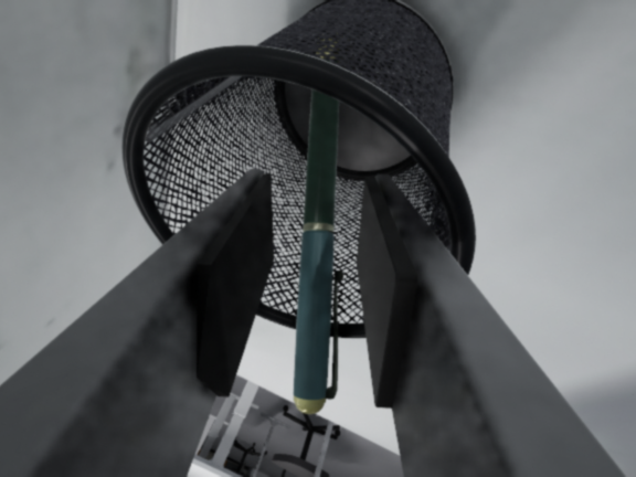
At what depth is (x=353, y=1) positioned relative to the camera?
11.5cm

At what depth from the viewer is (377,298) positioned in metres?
0.06

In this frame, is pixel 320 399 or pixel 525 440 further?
pixel 320 399

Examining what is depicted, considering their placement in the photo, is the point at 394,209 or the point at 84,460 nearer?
the point at 84,460

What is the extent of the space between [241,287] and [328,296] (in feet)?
0.16

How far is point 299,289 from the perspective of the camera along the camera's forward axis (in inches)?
4.31

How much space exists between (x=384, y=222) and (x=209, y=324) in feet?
0.12

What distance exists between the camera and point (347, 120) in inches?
6.32

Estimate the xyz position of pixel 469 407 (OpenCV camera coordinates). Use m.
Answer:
(0.013, 0.015, 0.028)

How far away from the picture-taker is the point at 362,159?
173 mm

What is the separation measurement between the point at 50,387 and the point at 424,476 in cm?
4.0

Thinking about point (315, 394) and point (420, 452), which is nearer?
point (420, 452)

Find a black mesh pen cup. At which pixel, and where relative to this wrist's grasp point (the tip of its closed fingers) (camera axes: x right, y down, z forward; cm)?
(379,96), offset (1.0, -1.8, -4.4)

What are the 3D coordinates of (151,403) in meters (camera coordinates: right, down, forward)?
(-0.019, 0.018, 0.036)

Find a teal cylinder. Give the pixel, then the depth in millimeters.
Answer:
(305, 359), 103 millimeters

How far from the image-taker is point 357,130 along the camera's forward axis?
16.2 centimetres

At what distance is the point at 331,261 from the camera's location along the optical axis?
0.364 feet

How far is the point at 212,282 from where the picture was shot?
4.7 centimetres
